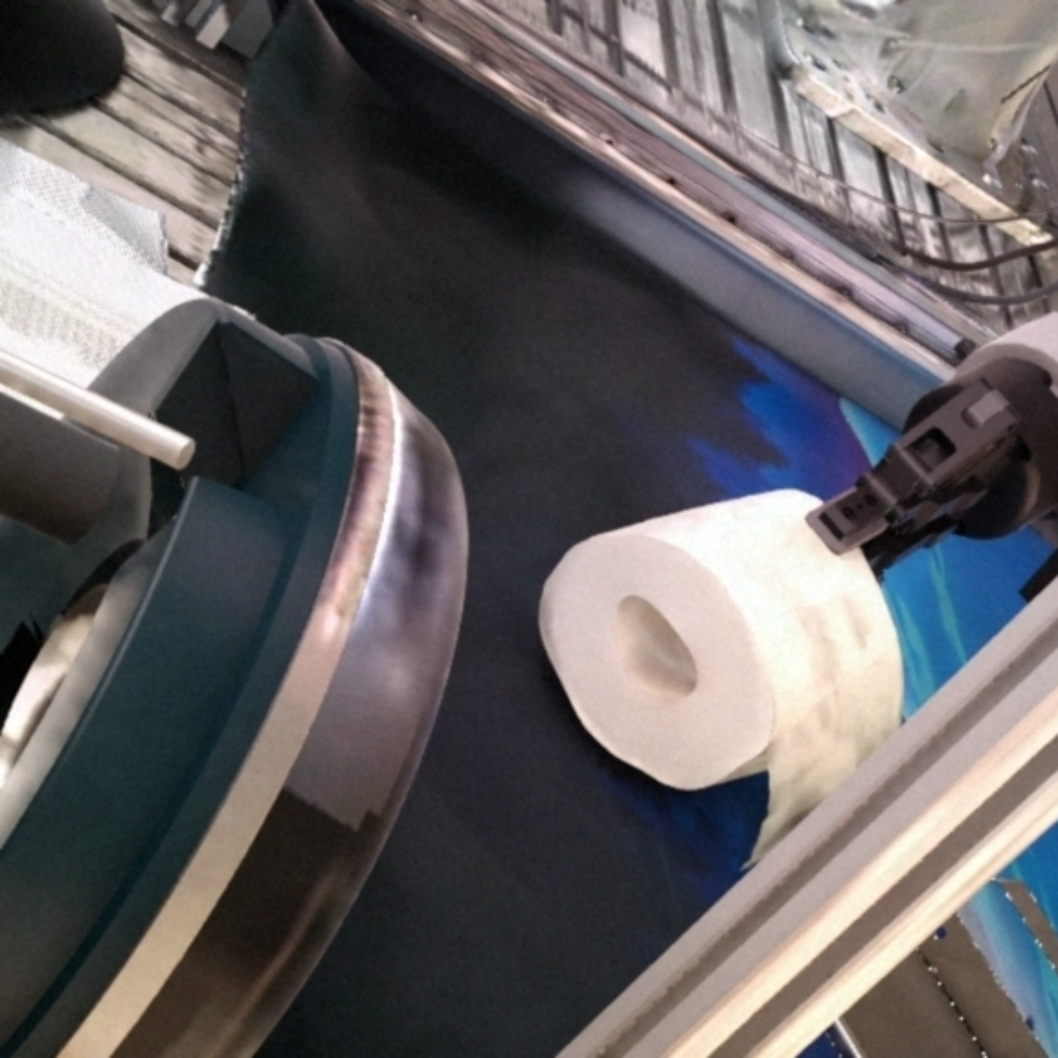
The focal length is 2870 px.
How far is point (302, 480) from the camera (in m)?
0.688
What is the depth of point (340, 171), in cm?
135.4
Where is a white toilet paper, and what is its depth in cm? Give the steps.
Pixel: (662, 678)
Edges: (614, 754), (828, 549)
Size in the image = sqrt((828 - 614)**2 + (754 - 549)**2) = 296 px
Physical size ~ 12.4 cm
Distance = focal length * physical size / size in the image = 2870 * 12.4 / 296 = 120.2 cm
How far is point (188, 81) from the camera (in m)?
1.327
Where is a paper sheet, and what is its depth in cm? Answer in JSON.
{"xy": [129, 239], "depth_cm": 119.4}
